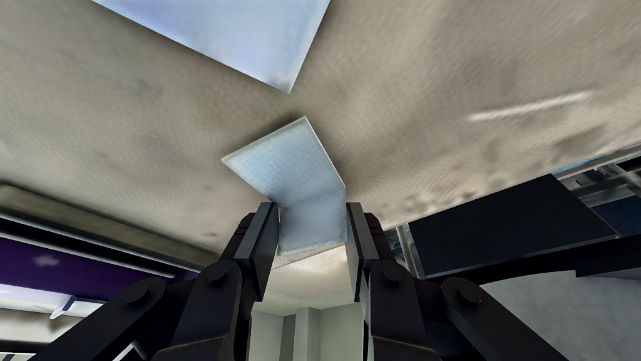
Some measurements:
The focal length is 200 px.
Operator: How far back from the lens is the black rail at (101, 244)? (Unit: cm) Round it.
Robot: around 13 cm
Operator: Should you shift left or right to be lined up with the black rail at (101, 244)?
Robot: left
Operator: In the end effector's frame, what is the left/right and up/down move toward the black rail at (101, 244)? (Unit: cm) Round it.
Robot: 13 cm to the left, then 3 cm down
